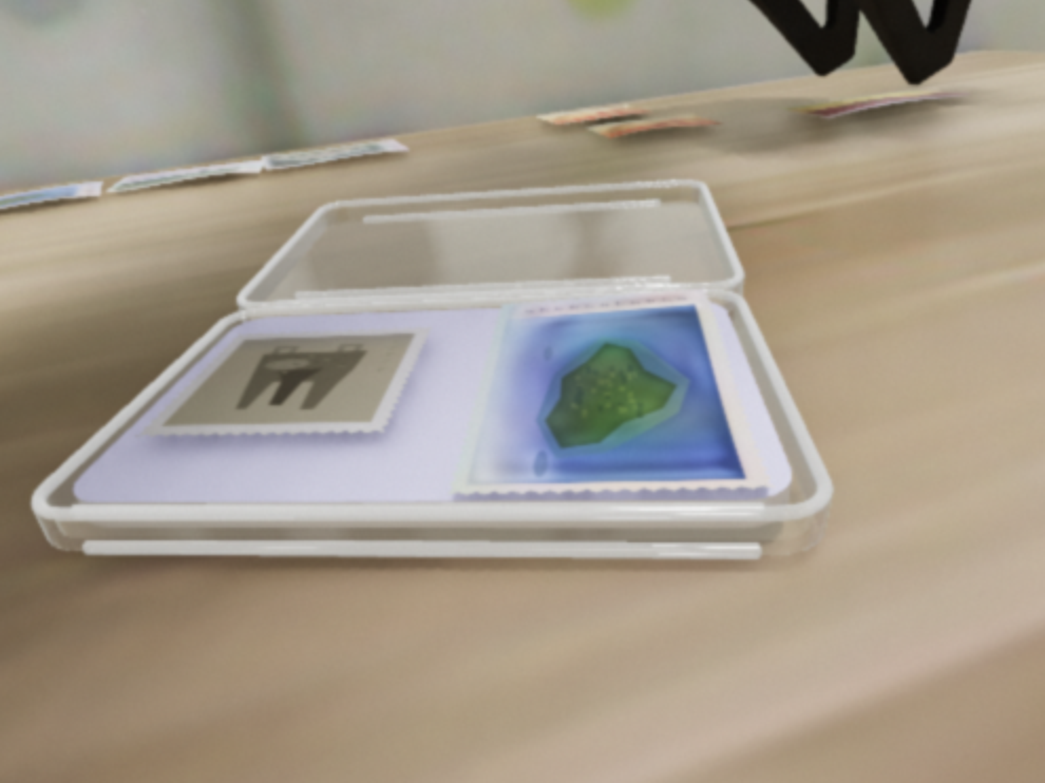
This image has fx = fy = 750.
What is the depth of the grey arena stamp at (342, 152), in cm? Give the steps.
Physical size ≈ 5.0 cm
Edge pixels: (263, 163), (400, 145)
Apparent size = √((400 - 263)² + (163 - 145)²) = 138 px
Distance from the camera = focal length · physical size / apparent size = 750 · 5.0 / 138 = 27.2 cm
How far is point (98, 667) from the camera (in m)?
0.066
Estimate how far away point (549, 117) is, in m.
0.305
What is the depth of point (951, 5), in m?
0.230
